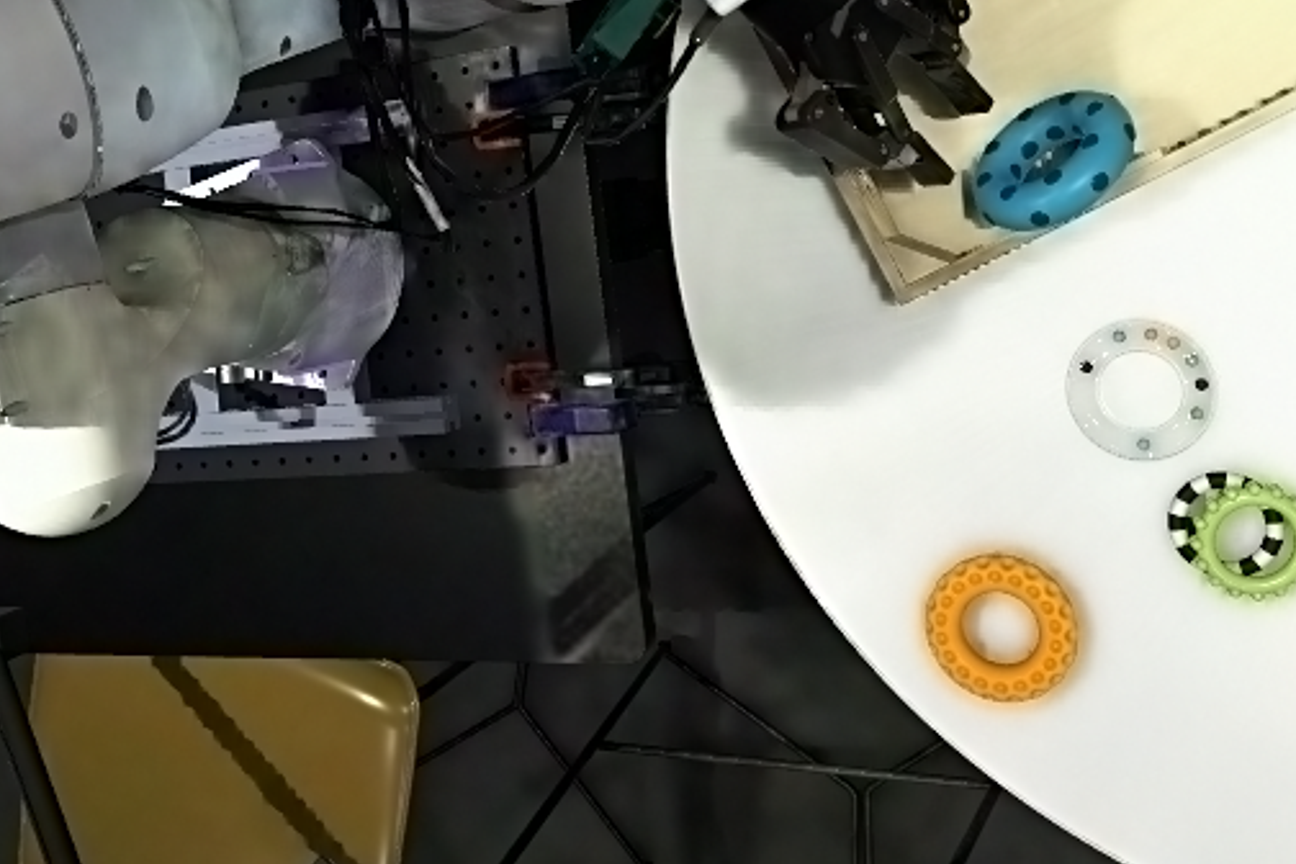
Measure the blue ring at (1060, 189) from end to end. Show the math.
Real size ≈ 9.5 cm
Edge pixels: (974, 201), (1133, 121)
Size in the image = sqrt((1133 - 974)^2 + (201 - 121)^2) = 178 px
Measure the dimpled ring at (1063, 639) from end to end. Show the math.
Real size ≈ 8.7 cm
Edge pixels: (946, 573), (1056, 683)
Size in the image = sqrt((1056 - 946)^2 + (683 - 573)^2) = 156 px
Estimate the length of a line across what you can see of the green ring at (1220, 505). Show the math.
Real size ≈ 6.2 cm
Edge pixels: (1243, 489), (1266, 593)
Size in the image = sqrt((1266 - 1243)^2 + (593 - 489)^2) = 107 px
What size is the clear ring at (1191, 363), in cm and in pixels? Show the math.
Real size ≈ 8.4 cm
Edge pixels: (1143, 316), (1143, 462)
Size in the image = 462 - 316 = 146 px
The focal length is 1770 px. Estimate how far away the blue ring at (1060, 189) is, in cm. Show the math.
Depth = focal length * real size / size in the image = 1770 * 9.5 / 178 = 94.5 cm
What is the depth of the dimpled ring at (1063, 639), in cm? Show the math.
Depth = focal length * real size / size in the image = 1770 * 8.7 / 156 = 98.7 cm
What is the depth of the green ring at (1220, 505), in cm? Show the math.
Depth = focal length * real size / size in the image = 1770 * 6.2 / 107 = 102.6 cm
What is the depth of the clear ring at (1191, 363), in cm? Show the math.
Depth = focal length * real size / size in the image = 1770 * 8.4 / 146 = 101.8 cm
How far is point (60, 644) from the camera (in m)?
1.528
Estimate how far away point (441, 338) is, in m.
1.316
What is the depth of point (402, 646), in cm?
136.3
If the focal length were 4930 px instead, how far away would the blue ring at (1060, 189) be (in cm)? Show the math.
Depth = focal length * real size / size in the image = 4930 * 9.5 / 178 = 263.1 cm
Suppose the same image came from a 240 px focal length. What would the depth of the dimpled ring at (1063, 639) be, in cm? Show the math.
Depth = focal length * real size / size in the image = 240 * 8.7 / 156 = 13.4 cm
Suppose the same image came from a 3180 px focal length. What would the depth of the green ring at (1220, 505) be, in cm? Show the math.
Depth = focal length * real size / size in the image = 3180 * 6.2 / 107 = 184.3 cm
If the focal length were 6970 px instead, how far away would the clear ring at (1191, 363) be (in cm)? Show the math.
Depth = focal length * real size / size in the image = 6970 * 8.4 / 146 = 401.0 cm
